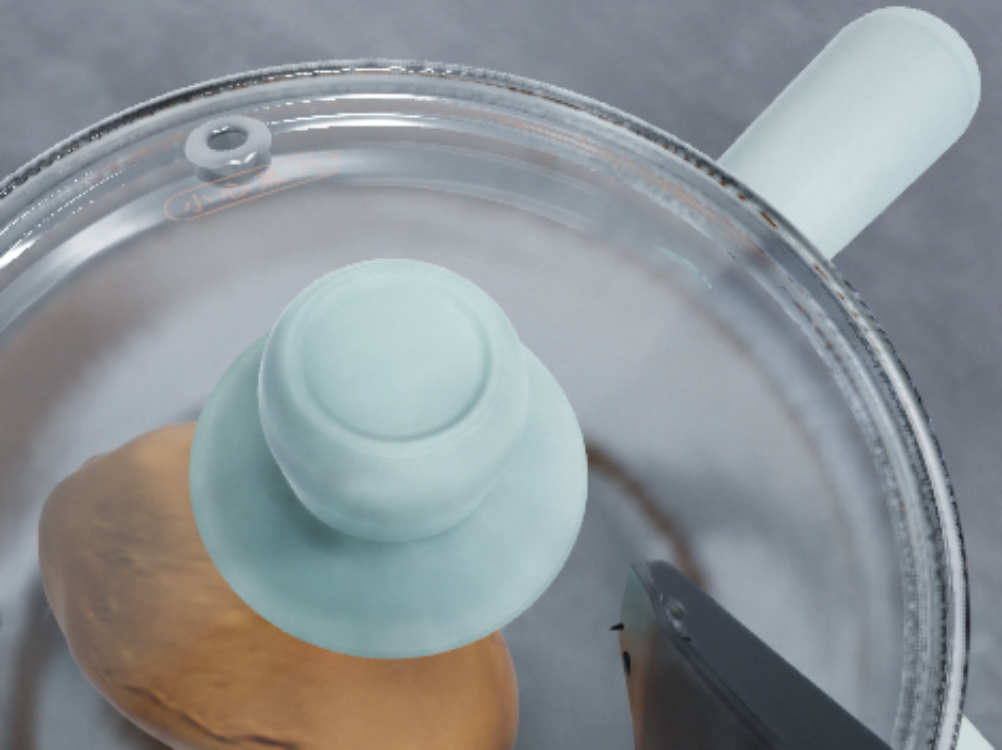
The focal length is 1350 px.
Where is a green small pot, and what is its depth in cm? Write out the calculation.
Location: (857, 86)
Endpoints: (805, 66), (916, 177)
Apparent size = sqrt((916 - 805)^2 + (177 - 66)^2) = 157 px
True size: about 3.0 cm
Distance = focal length * true size / apparent size = 1350 * 3.0 / 157 = 25.8 cm
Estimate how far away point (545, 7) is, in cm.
42.7
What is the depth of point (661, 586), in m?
0.117
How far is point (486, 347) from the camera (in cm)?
14.7
